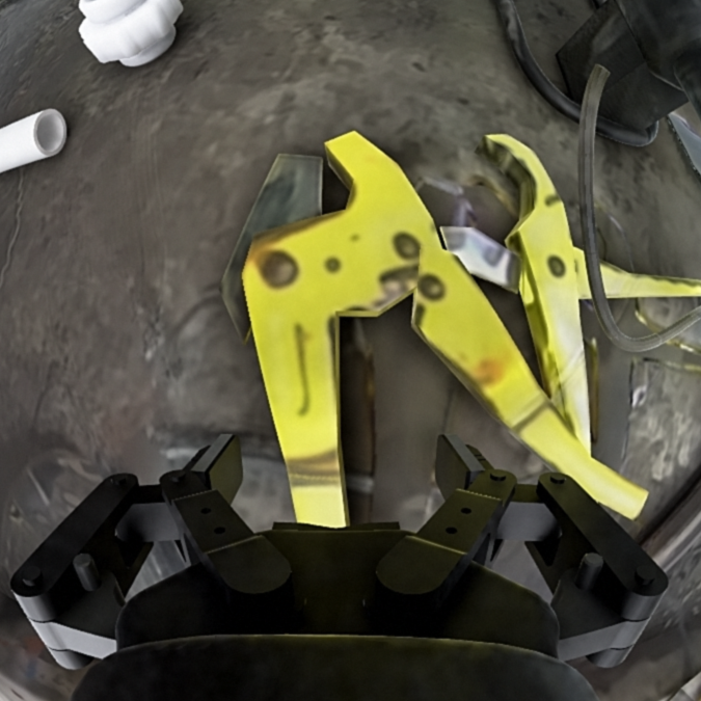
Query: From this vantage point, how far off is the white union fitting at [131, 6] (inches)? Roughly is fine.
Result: Estimated at 5 in.
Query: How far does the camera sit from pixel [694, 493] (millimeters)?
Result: Roughly 161 mm.
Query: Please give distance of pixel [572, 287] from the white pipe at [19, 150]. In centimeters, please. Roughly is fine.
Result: My estimate is 32 cm.
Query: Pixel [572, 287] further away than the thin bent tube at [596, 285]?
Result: Yes
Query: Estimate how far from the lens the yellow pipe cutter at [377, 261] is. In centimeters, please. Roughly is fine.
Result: It's about 14 cm away.
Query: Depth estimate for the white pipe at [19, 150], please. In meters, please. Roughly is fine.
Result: Around 0.14 m.
